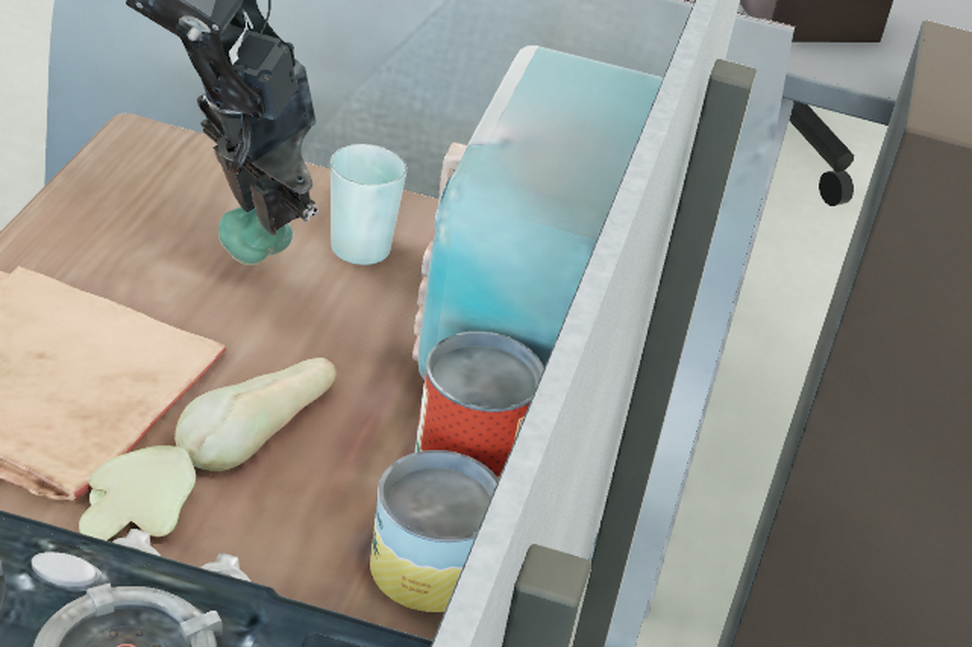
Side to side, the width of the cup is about 46 millimeters.
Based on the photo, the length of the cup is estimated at 81 millimeters.
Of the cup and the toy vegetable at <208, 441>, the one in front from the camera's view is the toy vegetable.
